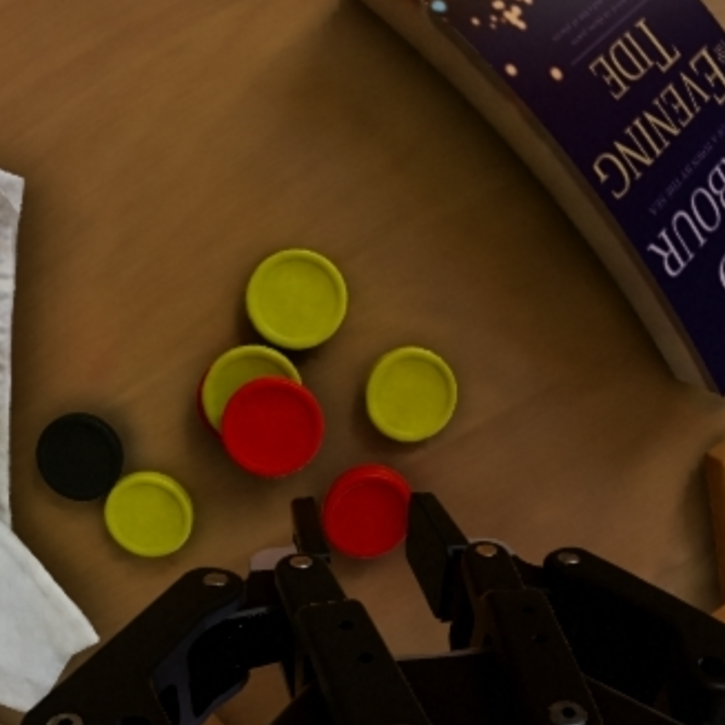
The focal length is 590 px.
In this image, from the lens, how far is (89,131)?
168 millimetres

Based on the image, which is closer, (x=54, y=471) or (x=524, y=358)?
(x=54, y=471)

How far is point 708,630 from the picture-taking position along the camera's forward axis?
0.307 ft

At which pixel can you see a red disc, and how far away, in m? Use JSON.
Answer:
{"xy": [353, 526], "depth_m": 0.195}

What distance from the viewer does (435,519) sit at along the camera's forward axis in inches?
5.80

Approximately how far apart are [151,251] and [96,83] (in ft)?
0.20

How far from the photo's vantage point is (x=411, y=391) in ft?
0.64

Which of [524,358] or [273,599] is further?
[524,358]

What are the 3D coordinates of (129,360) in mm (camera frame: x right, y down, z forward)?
(-76, -2, 184)

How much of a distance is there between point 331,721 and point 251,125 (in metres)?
0.17

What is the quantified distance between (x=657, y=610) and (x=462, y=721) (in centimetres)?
5.2

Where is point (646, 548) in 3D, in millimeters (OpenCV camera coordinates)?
(128, 76, 232)

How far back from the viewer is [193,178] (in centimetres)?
17.7

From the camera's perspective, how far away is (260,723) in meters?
0.22

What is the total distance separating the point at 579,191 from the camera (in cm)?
17.7

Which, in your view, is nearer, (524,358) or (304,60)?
(304,60)

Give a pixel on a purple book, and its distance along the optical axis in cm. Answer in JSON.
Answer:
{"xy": [659, 138], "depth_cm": 17.0}

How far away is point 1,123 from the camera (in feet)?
0.53

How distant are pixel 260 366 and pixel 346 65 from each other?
104mm
